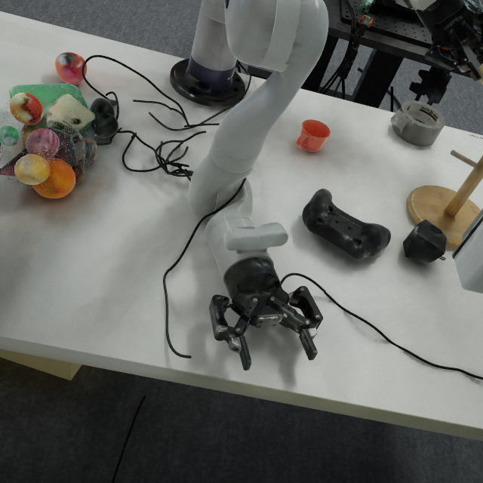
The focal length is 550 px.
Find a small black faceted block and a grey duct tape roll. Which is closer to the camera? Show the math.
Small black faceted block: at (416, 248), depth ~ 91.7 cm
Grey duct tape roll: at (419, 116), depth ~ 123.8 cm
Comparison: 91.7 < 123.8
Closer to the camera: small black faceted block
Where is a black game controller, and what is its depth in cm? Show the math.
Location: (318, 209)
Edge pixels: (307, 203), (381, 251)
Span in the image = sqrt((381 - 307)**2 + (251 - 203)**2) = 88 px
True span ~ 14.3 cm
Depth = focal length * true span / span in the image = 550 * 14.3 / 88 = 89.4 cm
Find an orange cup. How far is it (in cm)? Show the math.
Location: (315, 140)
Edge pixels: (300, 131), (325, 140)
Span in the image = sqrt((325 - 300)**2 + (140 - 131)**2) = 27 px
True span ~ 5.3 cm
Depth = focal length * true span / span in the image = 550 * 5.3 / 27 = 108.0 cm
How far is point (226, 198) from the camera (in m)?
0.86
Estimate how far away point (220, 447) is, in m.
1.40
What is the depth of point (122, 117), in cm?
102.3
